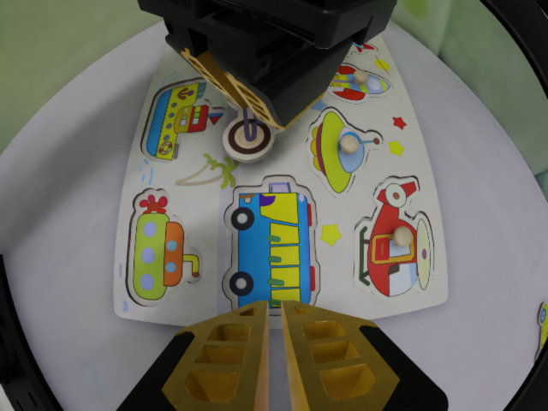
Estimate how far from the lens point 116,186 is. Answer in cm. Estimated at 15cm.
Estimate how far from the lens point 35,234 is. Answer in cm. Estimated at 14cm.
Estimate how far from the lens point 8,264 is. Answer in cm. Estimated at 13cm.
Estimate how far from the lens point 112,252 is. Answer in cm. Estimated at 14cm.
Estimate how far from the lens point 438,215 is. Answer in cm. Estimated at 14cm.
